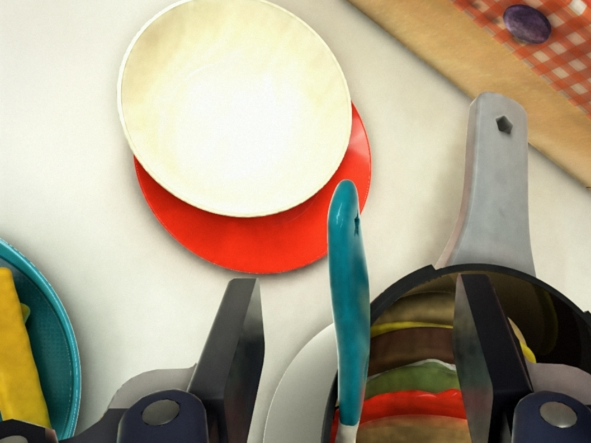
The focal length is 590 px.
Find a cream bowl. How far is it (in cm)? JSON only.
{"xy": [185, 76], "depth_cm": 23.1}
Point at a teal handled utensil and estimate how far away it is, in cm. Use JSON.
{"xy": [351, 314], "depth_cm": 13.0}
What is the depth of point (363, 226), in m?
0.262
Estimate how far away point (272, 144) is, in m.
0.242
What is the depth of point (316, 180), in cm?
21.9
